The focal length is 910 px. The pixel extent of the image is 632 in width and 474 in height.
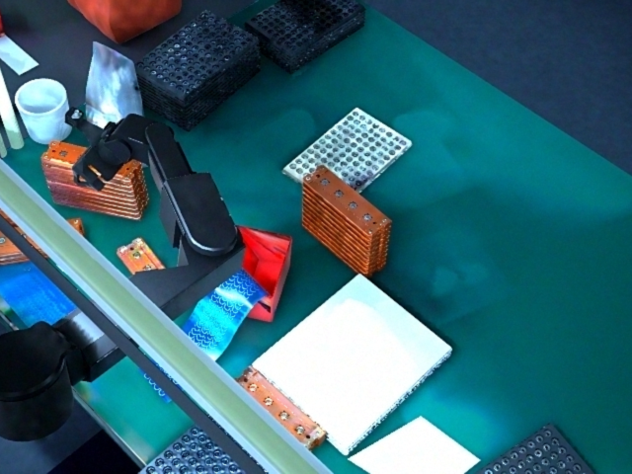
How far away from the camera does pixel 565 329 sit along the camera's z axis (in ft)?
5.869

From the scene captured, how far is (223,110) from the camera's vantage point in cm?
212.9

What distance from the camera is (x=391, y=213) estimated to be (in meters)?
1.954

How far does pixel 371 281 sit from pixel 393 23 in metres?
0.806

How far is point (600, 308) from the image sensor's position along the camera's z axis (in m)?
1.820

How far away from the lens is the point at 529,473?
1.602 meters

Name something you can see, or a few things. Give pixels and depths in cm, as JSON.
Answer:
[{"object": "white cylinder", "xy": [33, 108], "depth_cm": 207.0}]

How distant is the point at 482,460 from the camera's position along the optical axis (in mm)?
1620

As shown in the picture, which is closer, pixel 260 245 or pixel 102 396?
pixel 102 396

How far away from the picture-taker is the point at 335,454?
1.622 m

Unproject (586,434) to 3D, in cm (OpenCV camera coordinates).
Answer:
(49.4, 36.2, 165.4)

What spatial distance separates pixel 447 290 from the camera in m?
1.838

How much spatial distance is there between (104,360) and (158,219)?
642 mm

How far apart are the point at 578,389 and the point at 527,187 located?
0.500 m

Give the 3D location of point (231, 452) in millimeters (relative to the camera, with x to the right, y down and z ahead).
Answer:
(-104, 267, 1129)

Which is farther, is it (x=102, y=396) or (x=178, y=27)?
(x=178, y=27)

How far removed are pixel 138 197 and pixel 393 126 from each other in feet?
2.019

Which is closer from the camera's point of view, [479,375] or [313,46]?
[479,375]
